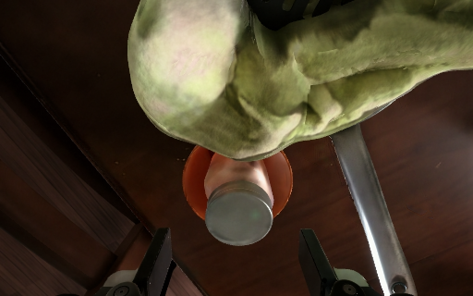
Q: quick one: wrist camera frame, up or down for the fingers to point at point <394, 282>
A: down
Q: Is point <439, 175> further left than the gripper is?
A: no
Q: What is the projected distance from the fingertips to point <394, 282> along the approach direction, in inches? No need to be exact. Leave out the unit.
A: 1
Q: Is the steel pot seen at <381, 226> on the gripper's line, within 2 inches?
A: no
